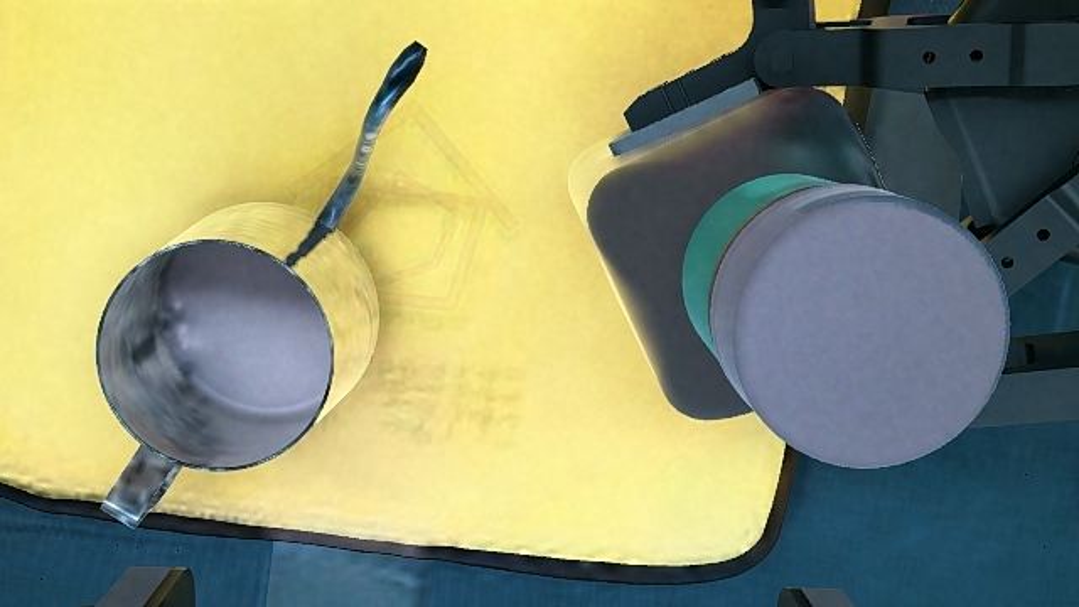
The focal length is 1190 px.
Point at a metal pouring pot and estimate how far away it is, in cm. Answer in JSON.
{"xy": [172, 336], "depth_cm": 39.1}
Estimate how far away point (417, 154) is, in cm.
38.7
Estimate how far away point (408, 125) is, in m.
0.386
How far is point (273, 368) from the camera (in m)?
0.393
